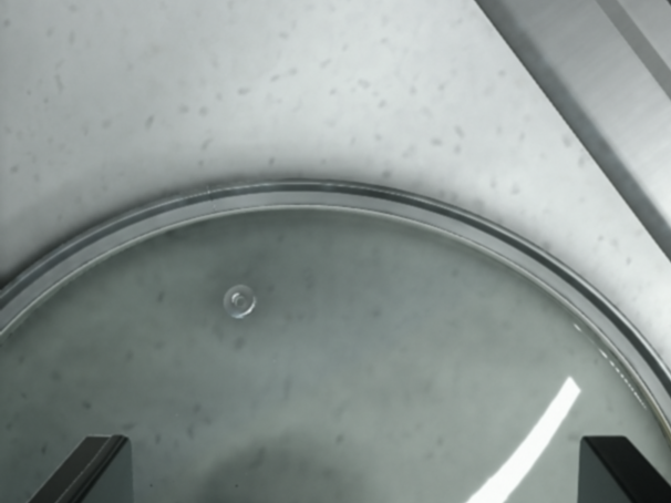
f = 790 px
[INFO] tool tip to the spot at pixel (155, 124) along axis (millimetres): 124
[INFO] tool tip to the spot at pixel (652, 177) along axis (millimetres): 116
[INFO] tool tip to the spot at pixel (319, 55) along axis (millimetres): 126
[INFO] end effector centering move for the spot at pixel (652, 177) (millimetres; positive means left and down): (-93, -44)
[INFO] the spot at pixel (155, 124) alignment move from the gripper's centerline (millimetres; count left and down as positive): (+64, -61)
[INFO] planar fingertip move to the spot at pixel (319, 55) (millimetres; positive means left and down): (+11, -82)
